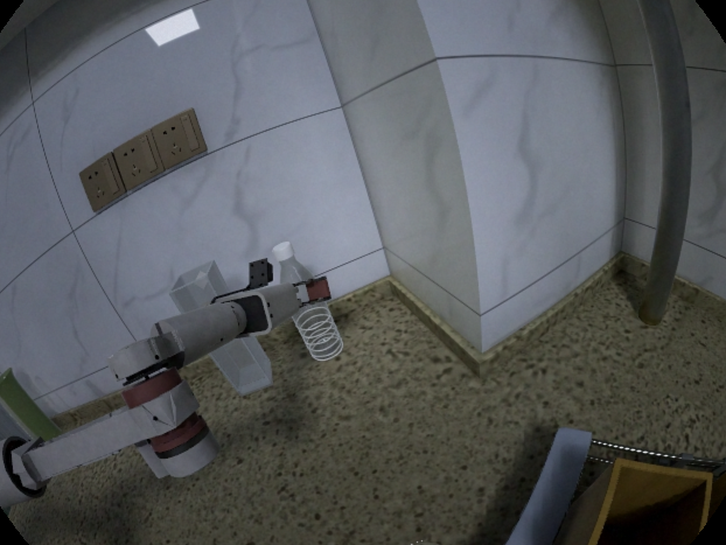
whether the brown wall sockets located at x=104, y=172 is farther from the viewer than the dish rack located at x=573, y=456 yes
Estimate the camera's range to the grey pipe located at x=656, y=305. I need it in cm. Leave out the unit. 30.9
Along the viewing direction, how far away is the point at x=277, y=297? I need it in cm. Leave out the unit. 29.8
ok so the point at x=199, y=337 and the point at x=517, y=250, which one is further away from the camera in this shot point at x=517, y=250
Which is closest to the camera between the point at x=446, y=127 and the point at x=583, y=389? point at x=446, y=127
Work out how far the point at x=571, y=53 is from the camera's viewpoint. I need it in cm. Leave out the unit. 26.1
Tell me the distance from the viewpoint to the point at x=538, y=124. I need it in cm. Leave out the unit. 28.4
